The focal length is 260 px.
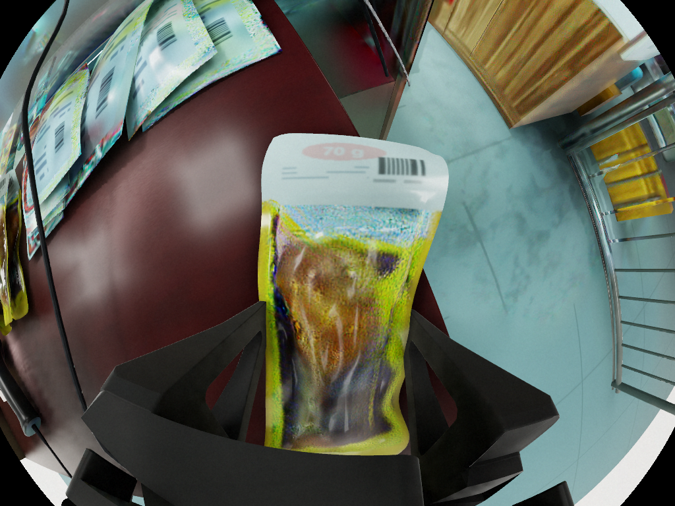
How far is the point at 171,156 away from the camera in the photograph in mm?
125

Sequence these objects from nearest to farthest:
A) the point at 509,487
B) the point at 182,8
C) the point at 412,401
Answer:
the point at 412,401 → the point at 182,8 → the point at 509,487

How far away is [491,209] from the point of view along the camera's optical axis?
881mm

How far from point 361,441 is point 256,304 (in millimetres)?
86

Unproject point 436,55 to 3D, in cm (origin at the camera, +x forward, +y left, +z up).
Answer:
(90.3, -45.3, 91.1)

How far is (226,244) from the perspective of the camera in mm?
122

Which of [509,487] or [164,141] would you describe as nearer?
[164,141]

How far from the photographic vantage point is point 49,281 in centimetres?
8.3

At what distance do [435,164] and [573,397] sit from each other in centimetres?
164.9

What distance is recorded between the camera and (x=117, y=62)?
0.341 feet

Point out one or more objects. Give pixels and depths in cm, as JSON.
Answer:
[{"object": "black cable", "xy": [74, 378], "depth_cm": 8.4}]

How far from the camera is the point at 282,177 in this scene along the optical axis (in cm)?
11.4

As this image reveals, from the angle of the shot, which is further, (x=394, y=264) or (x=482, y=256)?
(x=482, y=256)

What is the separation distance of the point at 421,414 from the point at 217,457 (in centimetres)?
7.9

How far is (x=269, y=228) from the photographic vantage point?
10.9 centimetres

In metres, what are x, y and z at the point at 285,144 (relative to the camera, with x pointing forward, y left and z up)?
(0.119, 0.025, 0.053)

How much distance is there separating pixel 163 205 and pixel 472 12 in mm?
1271

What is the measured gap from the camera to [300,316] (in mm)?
100
